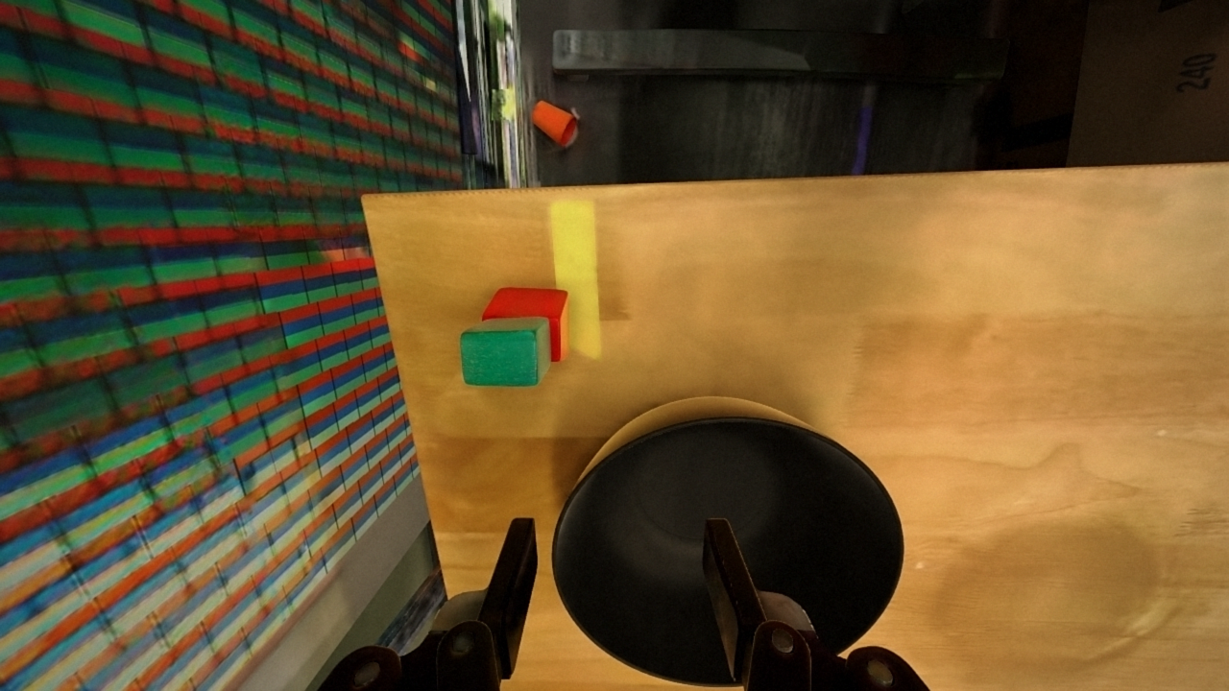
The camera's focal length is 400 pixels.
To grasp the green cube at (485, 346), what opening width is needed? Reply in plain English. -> Close to 4.3 cm.
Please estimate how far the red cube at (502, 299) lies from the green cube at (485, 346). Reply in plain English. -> I'd say 5.1 cm.
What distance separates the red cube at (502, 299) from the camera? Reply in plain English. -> 21.3 cm, roughly.
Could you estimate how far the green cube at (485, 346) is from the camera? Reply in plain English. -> 16.9 cm, roughly.
